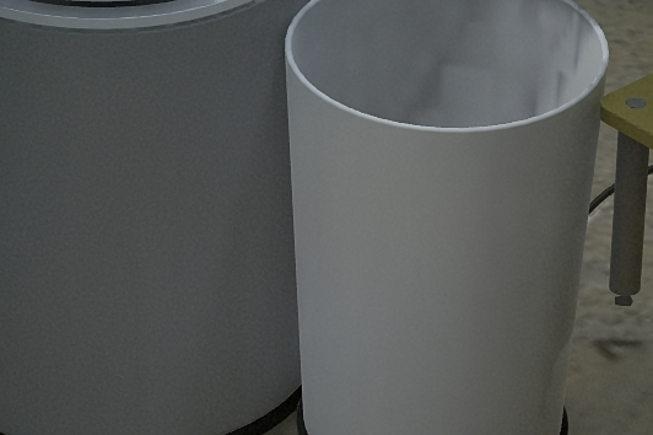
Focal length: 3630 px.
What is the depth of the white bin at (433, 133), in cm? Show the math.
Real size ≈ 18.0 cm
Opposite edges: (296, 259), (583, 259)
Apparent size = 583 − 296 = 287 px
Distance from the camera = focal length × real size ÷ apparent size = 3630 × 18.0 ÷ 287 = 227.7 cm
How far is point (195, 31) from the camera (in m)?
2.198
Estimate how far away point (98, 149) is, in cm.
222.6
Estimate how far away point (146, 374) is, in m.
2.323
